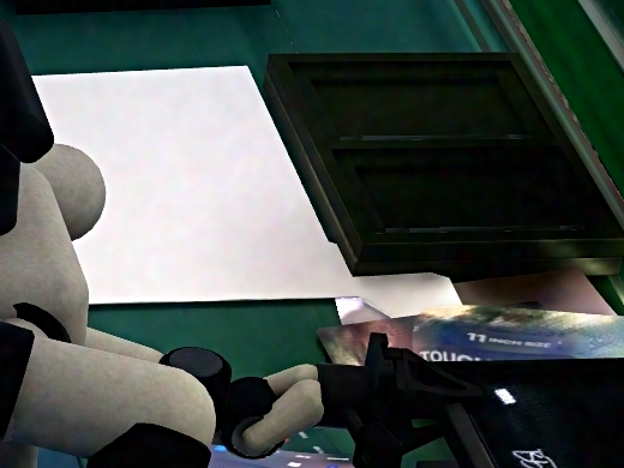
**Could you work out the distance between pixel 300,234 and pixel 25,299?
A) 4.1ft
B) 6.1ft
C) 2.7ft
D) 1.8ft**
A) 4.1ft

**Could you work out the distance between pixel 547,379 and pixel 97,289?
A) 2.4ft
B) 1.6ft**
A) 2.4ft

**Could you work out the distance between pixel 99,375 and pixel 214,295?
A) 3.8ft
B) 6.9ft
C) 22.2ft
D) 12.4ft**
A) 3.8ft

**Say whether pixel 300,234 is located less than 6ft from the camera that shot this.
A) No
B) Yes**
A) No

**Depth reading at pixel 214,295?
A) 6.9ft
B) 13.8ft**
B) 13.8ft

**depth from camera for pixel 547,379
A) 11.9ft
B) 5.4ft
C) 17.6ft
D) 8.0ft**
A) 11.9ft

